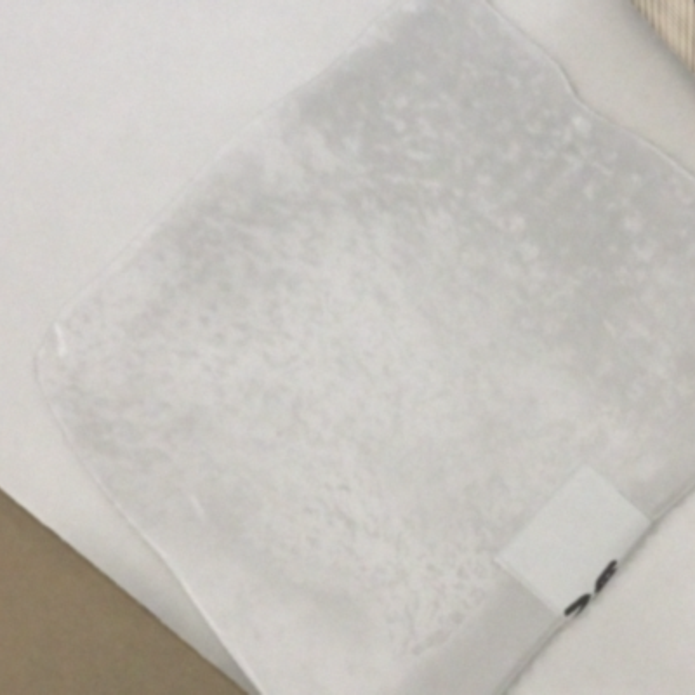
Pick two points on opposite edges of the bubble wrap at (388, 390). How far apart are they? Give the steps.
Physical size ≈ 24.6 cm
Edge pixels: (187, 594), (639, 137)
Size in the image = √((639 − 187)² + (594 − 137)²) = 643 px
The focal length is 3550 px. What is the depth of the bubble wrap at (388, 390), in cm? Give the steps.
Depth = focal length × physical size / size in the image = 3550 × 24.6 / 643 = 135.8 cm
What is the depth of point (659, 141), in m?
1.351
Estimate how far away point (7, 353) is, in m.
1.333
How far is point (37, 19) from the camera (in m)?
1.393
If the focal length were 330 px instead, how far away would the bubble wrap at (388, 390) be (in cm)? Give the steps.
Depth = focal length × physical size / size in the image = 330 × 24.6 / 643 = 12.6 cm
